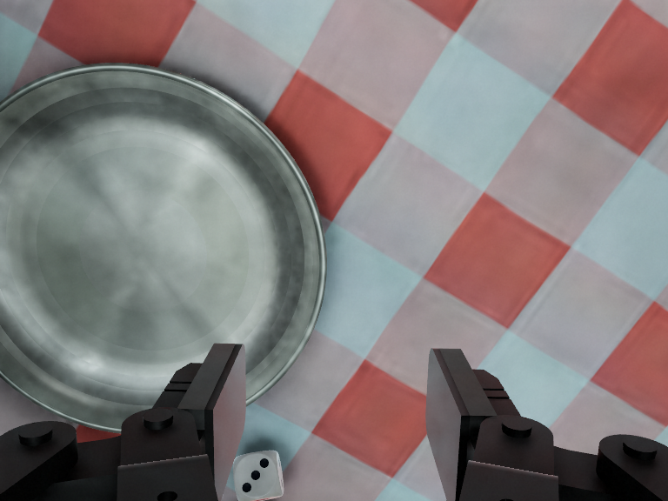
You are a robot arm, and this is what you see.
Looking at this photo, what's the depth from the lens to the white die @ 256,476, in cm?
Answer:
Depth: 25.4 centimetres.
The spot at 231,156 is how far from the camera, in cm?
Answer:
About 23.6 centimetres.
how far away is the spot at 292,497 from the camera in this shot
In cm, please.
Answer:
Close to 27.9 centimetres.
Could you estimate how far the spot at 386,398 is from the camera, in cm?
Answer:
The camera is 26.6 centimetres from the spot at 386,398.
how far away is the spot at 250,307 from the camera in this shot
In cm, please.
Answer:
The spot at 250,307 sits about 25.3 centimetres away.
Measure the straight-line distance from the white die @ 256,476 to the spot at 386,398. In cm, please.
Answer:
Roughly 6.0 centimetres.
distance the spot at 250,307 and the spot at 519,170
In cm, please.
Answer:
Straight line: 11.4 centimetres.
